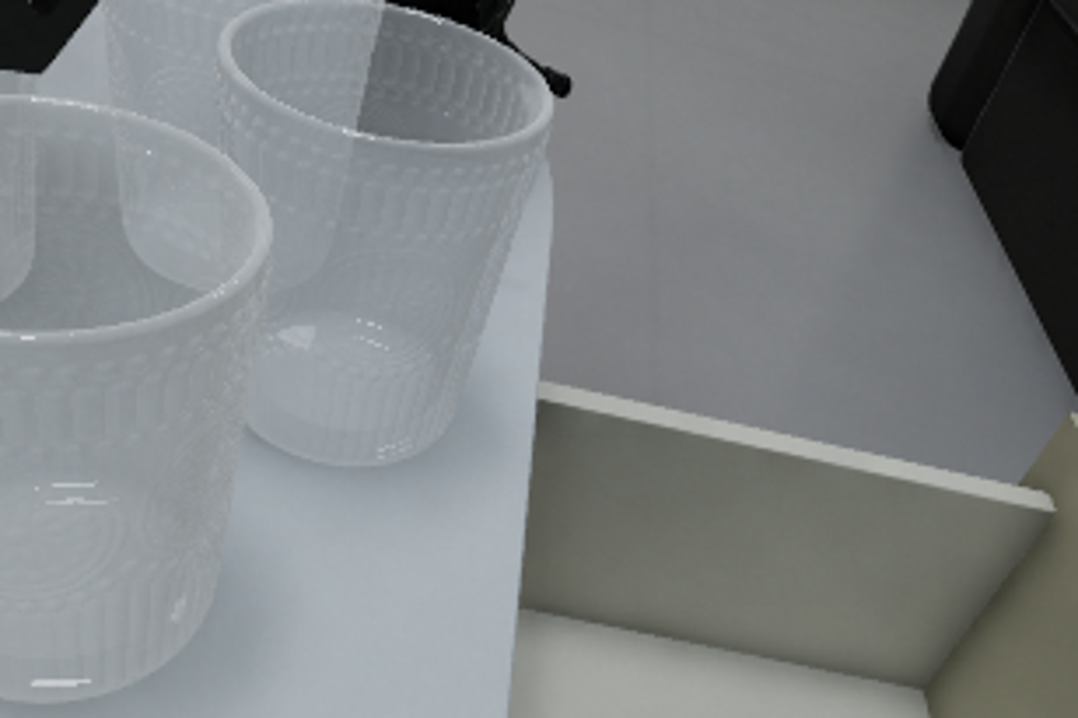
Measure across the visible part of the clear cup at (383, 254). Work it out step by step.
True span ≈ 11.9 cm
Opposite edges: (383, 4), (383, 465)
Span in the image = 465 − 4 = 461 px
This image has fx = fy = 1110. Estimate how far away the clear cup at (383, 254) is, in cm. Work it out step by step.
Depth = focal length × true span / span in the image = 1110 × 11.9 / 461 = 28.7 cm
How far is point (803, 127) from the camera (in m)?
1.58
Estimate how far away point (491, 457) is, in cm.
31.9
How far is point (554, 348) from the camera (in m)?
1.04
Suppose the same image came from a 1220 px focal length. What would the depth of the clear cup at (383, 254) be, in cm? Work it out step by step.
Depth = focal length × true span / span in the image = 1220 × 11.9 / 461 = 31.5 cm
